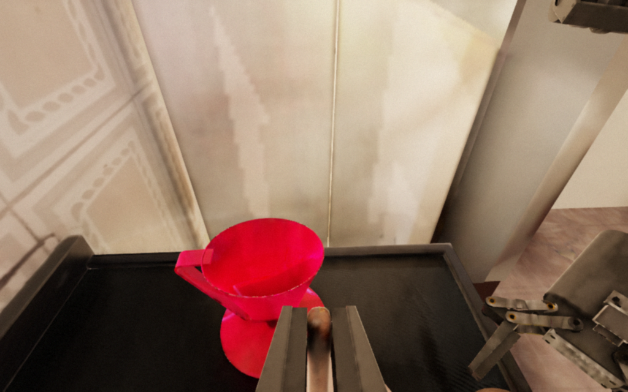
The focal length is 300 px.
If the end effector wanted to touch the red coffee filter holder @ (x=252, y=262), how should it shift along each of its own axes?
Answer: 2.9 inches to the left, 2.1 inches down, 7.3 inches forward
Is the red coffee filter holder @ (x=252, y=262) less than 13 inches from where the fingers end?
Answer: Yep
